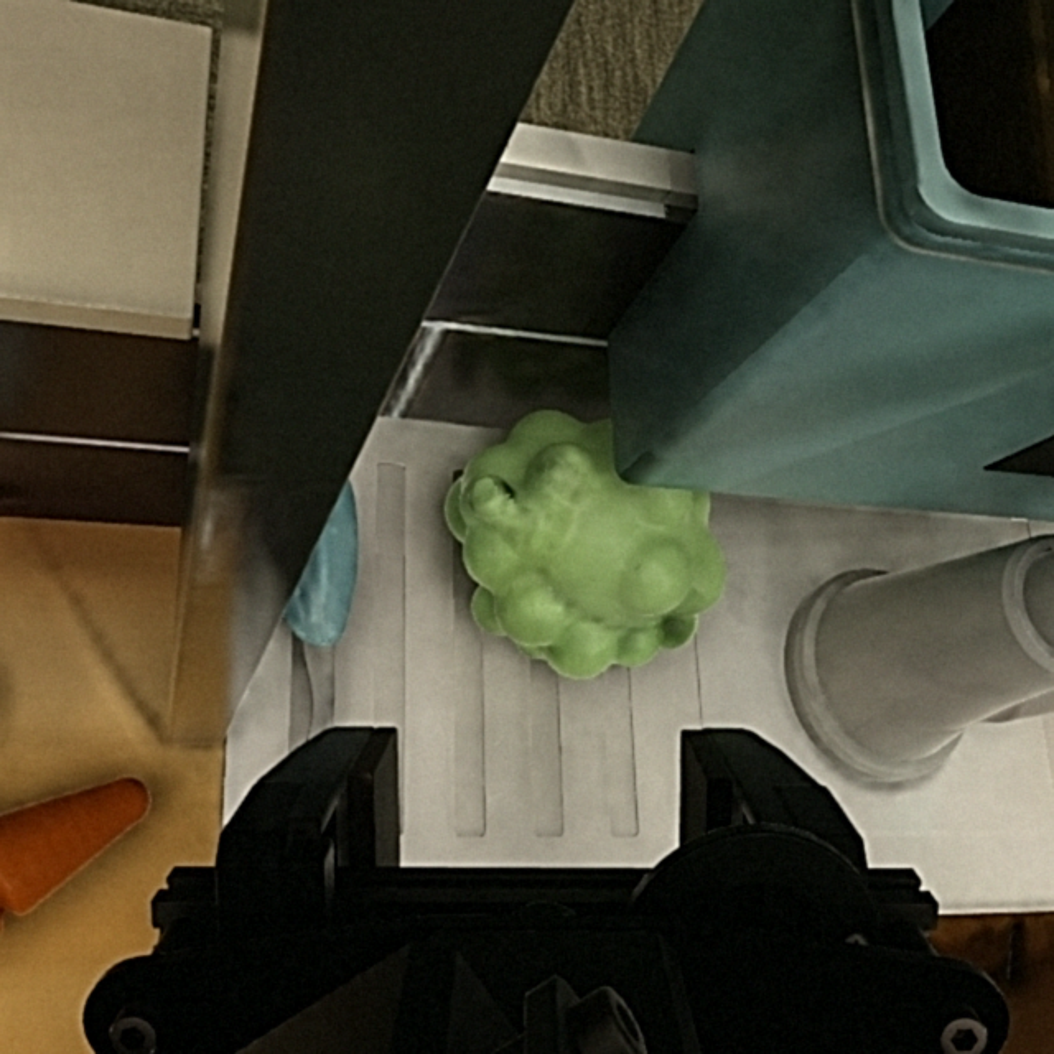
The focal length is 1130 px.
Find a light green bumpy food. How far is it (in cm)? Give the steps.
Pixel: (611, 592)
Edges: (467, 463), (693, 635)
Size in pixels = √((693 - 467)² + (635 - 463)²) = 284 px
Real size ≈ 6.2 cm
Depth = focal length · real size / size in pixels = 1130 · 6.2 / 284 = 24.7 cm
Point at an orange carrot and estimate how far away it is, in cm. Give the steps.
Pixel: (61, 827)
Edges: (28, 805), (80, 868)
Size in pixels = √((80 - 28)² + (868 - 805)²) = 82 px
Real size ≈ 1.5 cm
Depth = focal length · real size / size in pixels = 1130 · 1.5 / 82 = 20.7 cm
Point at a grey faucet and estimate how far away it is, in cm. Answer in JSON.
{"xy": [974, 648], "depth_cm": 22.7}
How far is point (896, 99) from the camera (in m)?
0.113
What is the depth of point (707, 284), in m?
0.179
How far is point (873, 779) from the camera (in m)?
0.272
